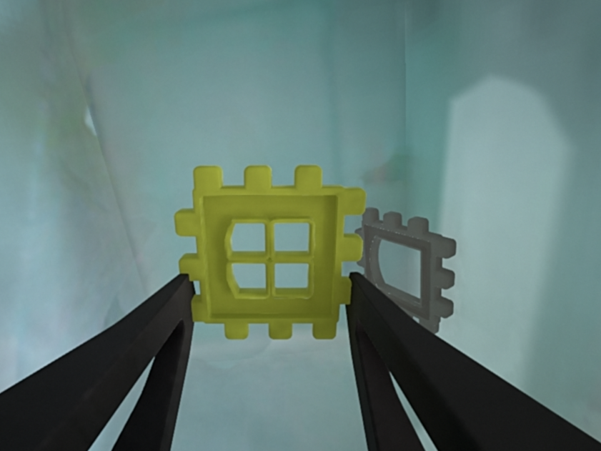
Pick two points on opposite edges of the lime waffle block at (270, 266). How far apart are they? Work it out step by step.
Actual span ~ 5.4 cm
Edges: (270, 166), (270, 337)
Apparent span = 337 - 166 = 171 px
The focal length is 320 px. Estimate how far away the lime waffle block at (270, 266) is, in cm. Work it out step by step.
Distance from the camera = focal length * actual span / apparent span = 320 * 5.4 / 171 = 10.1 cm
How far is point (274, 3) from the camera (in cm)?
14.5
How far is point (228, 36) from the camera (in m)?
0.149
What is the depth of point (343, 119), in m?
0.161
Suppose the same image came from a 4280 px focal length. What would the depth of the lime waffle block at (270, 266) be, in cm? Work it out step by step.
Distance from the camera = focal length * actual span / apparent span = 4280 * 5.4 / 171 = 135.2 cm
